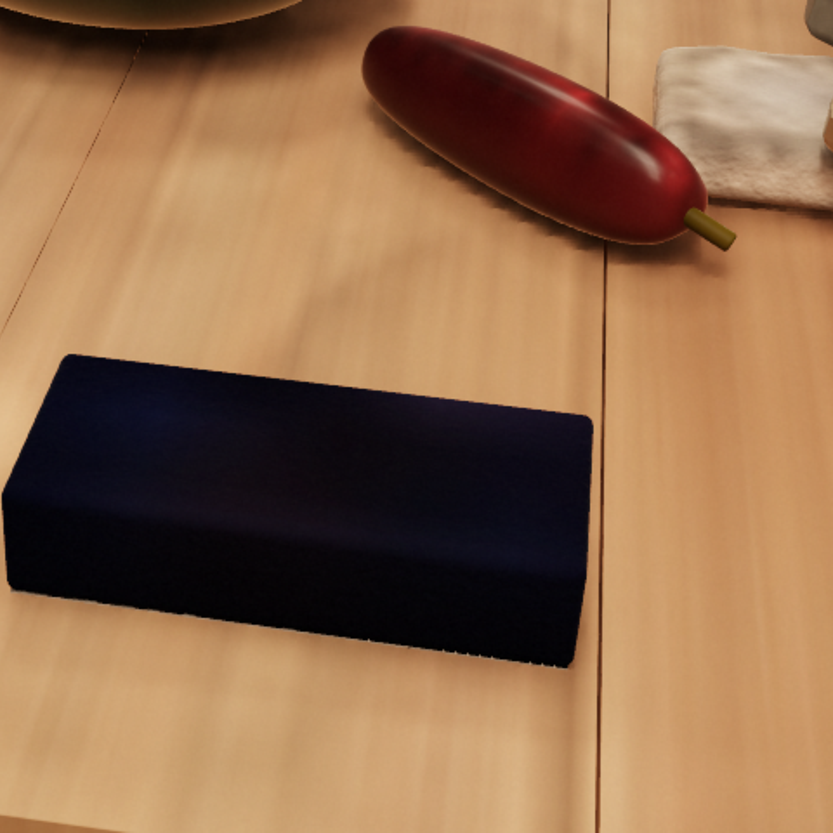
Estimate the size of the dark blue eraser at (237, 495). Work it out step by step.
Real size ≈ 12.4 cm
Edge pixels: (14, 465), (587, 544)
Size in the image = √((587 - 14)² + (544 - 465)²) = 578 px
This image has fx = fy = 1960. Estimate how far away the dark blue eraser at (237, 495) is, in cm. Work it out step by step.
Distance from the camera = focal length × real size / size in the image = 1960 × 12.4 / 578 = 42.0 cm
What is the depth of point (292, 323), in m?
0.531
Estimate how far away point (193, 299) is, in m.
0.539
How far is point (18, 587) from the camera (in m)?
0.432
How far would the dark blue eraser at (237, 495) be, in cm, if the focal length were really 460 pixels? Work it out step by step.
Distance from the camera = focal length × real size / size in the image = 460 × 12.4 / 578 = 9.9 cm
